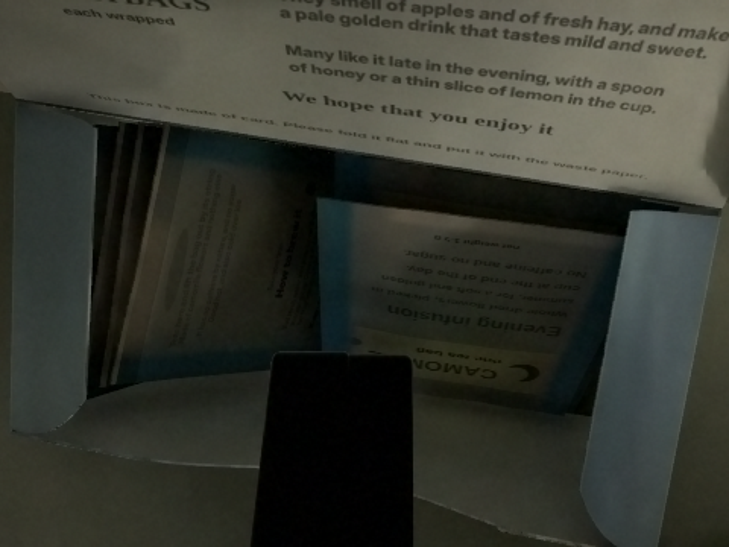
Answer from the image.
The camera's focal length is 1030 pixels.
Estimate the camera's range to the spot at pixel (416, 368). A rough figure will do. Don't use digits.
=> Twenty-six centimetres.
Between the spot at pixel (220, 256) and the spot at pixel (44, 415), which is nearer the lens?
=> The spot at pixel (44, 415).
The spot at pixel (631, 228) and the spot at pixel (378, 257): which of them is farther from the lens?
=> The spot at pixel (378, 257).
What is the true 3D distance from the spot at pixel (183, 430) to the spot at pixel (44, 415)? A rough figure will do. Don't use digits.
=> Three centimetres.
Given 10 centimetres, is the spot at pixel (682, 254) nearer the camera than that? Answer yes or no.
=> No.
